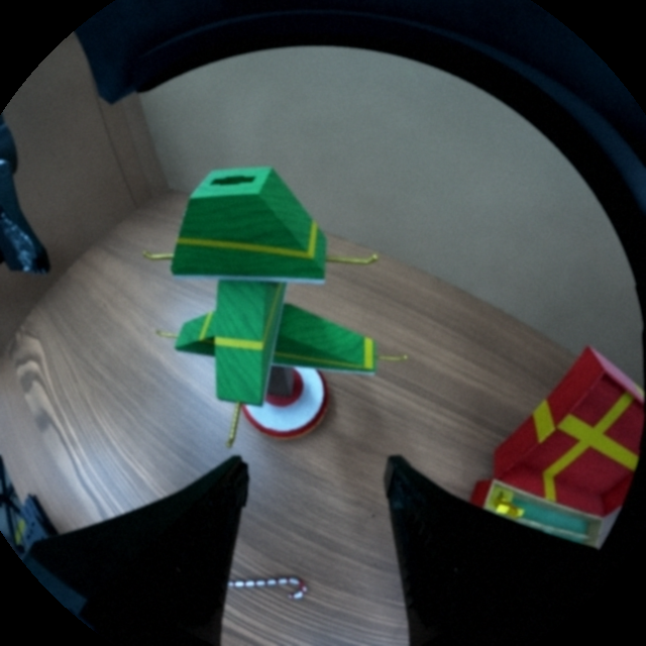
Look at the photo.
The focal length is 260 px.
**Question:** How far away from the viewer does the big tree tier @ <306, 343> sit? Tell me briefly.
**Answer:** About 18.0 centimetres.

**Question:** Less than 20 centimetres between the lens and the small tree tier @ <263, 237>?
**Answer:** yes

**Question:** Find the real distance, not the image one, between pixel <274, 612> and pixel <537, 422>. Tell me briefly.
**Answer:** roughly 37.7 centimetres

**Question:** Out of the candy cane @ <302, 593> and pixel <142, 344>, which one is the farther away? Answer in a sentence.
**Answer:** Pixel <142, 344> is more distant.

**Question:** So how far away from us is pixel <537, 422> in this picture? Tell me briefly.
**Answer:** Maybe 21.3 centimetres.

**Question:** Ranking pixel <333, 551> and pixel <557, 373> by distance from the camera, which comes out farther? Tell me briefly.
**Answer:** Pixel <557, 373>.

